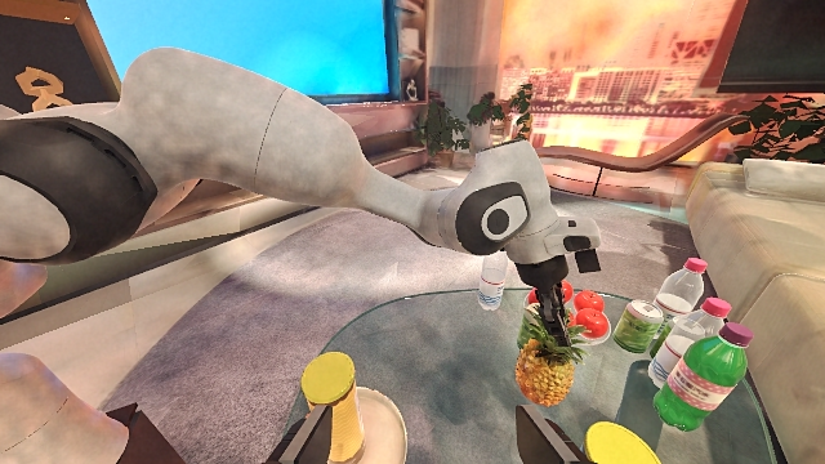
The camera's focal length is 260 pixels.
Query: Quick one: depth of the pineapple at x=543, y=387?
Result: 48cm.
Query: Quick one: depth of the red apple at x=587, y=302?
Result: 68cm.
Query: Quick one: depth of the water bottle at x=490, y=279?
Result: 69cm.
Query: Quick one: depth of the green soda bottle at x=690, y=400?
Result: 44cm.
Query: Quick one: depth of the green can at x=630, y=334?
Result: 60cm.
